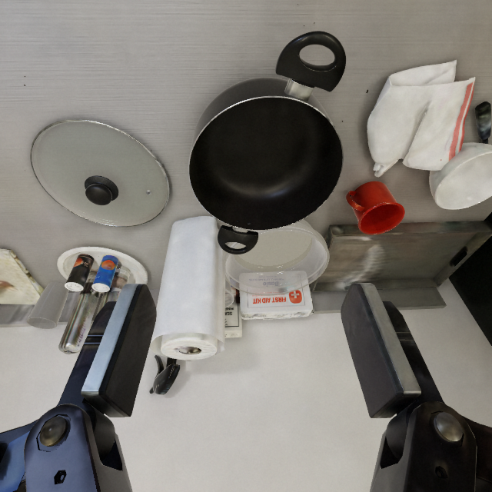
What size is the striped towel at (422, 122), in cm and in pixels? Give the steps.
Real size ≈ 18.4 cm
Edge pixels: (416, 66), (428, 169)
Apparent size = sqrt((428 - 416)^2 + (169 - 66)^2) = 104 px
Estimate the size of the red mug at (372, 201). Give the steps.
Real size ≈ 11.4 cm
Edge pixels: (364, 183), (387, 231)
Apparent size = sqrt((387 - 364)^2 + (231 - 183)^2) = 53 px
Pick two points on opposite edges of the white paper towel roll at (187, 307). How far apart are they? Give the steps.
Real size ≈ 30.5 cm
Edge pixels: (187, 361), (188, 218)
Apparent size = sqrt((188 - 187)^2 + (361 - 218)^2) = 143 px
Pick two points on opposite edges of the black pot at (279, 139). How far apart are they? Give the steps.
Real size ≈ 24.1 cm
Edge pixels: (235, 83), (323, 203)
Apparent size = sqrt((323 - 235)^2 + (203 - 83)^2) = 149 px
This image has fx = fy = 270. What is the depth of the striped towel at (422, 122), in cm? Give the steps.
Depth = focal length * real size / apparent size = 270 * 18.4 / 104 = 47.8 cm
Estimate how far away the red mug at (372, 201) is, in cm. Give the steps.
Depth = focal length * real size / apparent size = 270 * 11.4 / 53 = 58.1 cm
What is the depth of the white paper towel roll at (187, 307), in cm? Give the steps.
Depth = focal length * real size / apparent size = 270 * 30.5 / 143 = 57.6 cm
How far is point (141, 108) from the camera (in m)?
0.443
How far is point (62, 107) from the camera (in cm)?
43.6
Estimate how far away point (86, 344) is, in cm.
8.1
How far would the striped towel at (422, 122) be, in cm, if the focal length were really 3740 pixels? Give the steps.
Depth = focal length * real size / apparent size = 3740 * 18.4 / 104 = 661.7 cm
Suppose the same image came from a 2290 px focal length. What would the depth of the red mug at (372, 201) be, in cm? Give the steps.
Depth = focal length * real size / apparent size = 2290 * 11.4 / 53 = 492.6 cm
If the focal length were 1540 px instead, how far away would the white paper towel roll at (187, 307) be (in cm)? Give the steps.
Depth = focal length * real size / apparent size = 1540 * 30.5 / 143 = 328.5 cm
